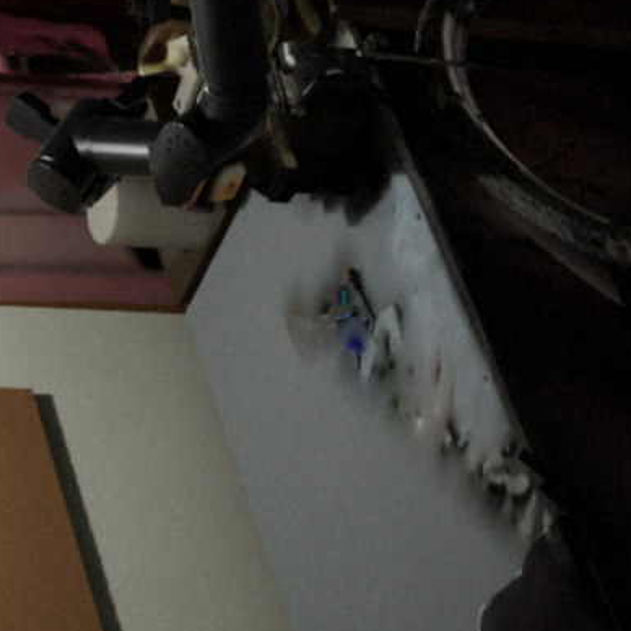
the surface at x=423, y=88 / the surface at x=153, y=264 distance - 0.82 m.
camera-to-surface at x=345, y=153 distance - 4.26 m.
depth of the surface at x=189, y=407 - 4.65 m.
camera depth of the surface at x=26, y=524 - 4.35 m.
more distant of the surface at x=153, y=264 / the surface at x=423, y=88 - The surface at x=153, y=264.
